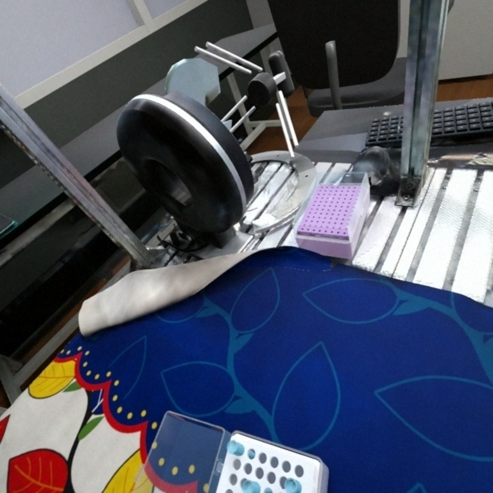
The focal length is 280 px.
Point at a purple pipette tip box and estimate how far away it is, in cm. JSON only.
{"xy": [337, 198], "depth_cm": 41.3}
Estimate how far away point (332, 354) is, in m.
0.331
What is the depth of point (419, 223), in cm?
41.1
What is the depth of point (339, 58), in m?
1.123
